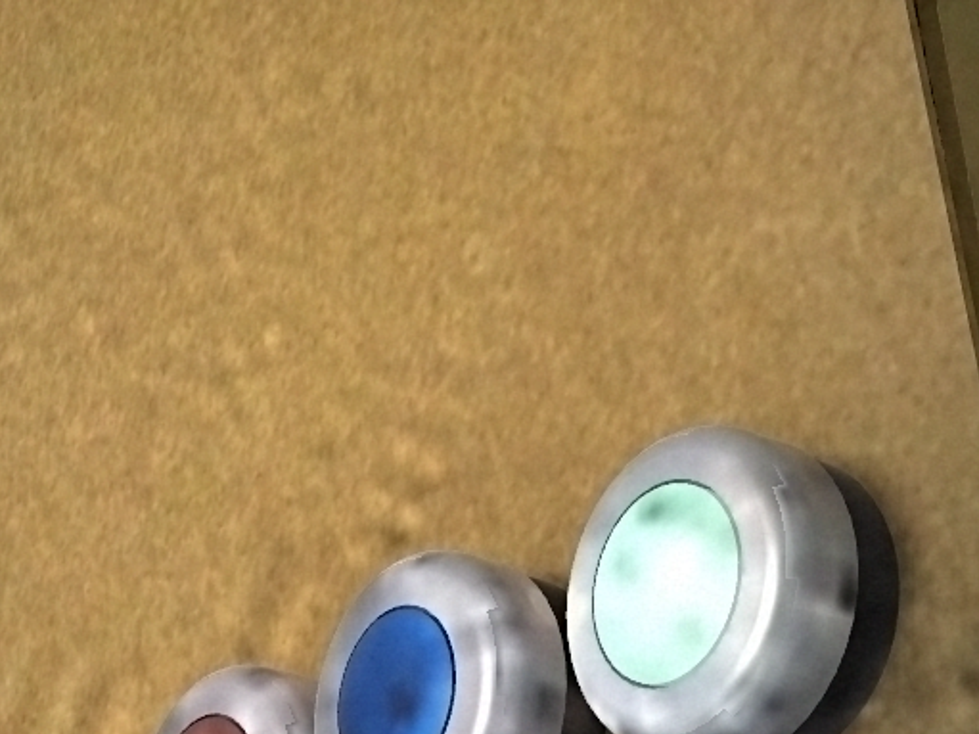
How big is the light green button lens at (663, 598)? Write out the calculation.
Real size ≈ 4.4 cm
Edges: (643, 683), (692, 485)
Size in pixels = √((692 − 643)² + (683 − 485)²) = 204 px
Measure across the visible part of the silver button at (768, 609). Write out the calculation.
Real size ≈ 7.4 cm
Edges: (575, 561), (892, 640)
Size in pixels = √((892 − 575)² + (640 − 561)²) = 327 px
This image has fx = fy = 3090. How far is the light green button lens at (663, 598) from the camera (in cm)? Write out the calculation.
Depth = focal length × real size ÷ size in pixels = 3090 × 4.4 ÷ 204 = 66.6 cm
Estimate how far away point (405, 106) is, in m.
0.829
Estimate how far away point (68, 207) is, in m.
0.953
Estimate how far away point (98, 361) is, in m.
0.921
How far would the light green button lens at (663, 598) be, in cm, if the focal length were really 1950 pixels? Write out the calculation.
Depth = focal length × real size ÷ size in pixels = 1950 × 4.4 ÷ 204 = 42.1 cm
